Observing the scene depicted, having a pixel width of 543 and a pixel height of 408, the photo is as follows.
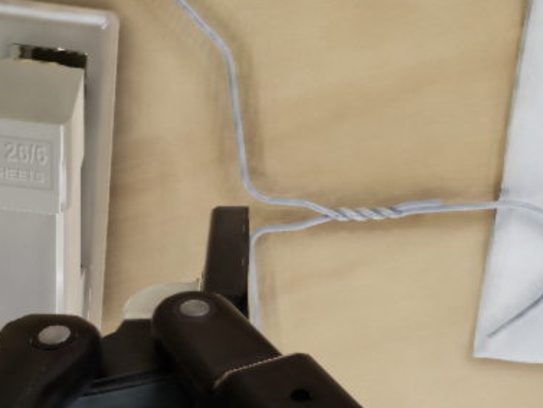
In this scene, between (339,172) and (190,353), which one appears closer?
(190,353)

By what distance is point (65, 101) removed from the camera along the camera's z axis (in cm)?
22.7

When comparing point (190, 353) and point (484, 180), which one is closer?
point (190, 353)

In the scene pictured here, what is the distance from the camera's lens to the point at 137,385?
0.12m

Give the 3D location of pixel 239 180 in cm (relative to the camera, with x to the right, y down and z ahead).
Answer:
(-1.1, -0.8, 29.4)

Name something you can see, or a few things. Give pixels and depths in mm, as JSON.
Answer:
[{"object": "stapler", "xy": [15, 198], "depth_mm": 234}, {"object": "thin wire", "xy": [438, 206], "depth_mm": 291}]

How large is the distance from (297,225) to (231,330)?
0.588 feet

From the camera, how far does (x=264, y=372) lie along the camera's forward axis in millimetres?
99

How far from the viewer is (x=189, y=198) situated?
297 millimetres

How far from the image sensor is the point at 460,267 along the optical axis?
308 millimetres

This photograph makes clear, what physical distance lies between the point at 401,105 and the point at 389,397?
111mm

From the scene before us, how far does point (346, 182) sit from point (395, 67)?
4.2 cm

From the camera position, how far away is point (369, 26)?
0.904 feet

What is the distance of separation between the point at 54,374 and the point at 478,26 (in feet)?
0.68

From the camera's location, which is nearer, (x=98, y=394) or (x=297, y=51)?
(x=98, y=394)

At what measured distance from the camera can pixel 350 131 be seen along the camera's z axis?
0.29 metres

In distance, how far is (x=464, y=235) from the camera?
0.30 meters

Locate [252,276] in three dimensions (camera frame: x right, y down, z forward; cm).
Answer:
(-0.6, 2.4, 29.8)
